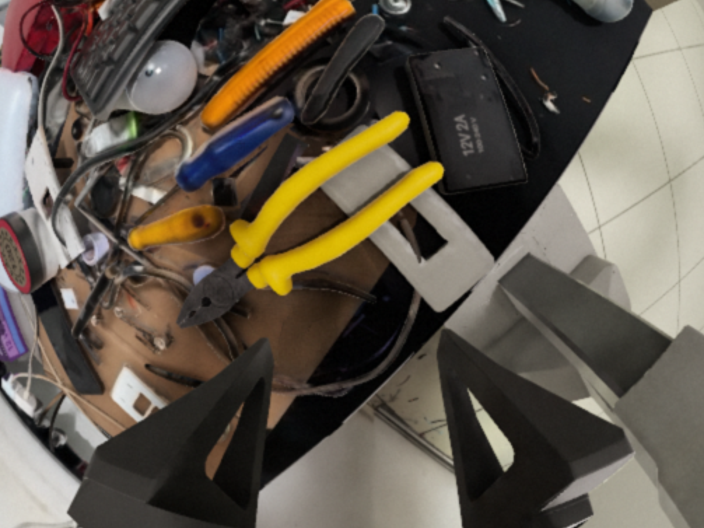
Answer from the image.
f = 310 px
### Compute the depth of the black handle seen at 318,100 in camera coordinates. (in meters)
0.16 m

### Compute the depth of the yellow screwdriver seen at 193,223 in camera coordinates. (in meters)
0.19 m

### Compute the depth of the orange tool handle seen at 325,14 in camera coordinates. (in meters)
0.14 m

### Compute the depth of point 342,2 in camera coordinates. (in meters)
0.14 m

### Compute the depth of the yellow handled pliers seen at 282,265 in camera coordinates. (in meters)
0.19 m

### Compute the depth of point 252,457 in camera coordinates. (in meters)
0.08 m

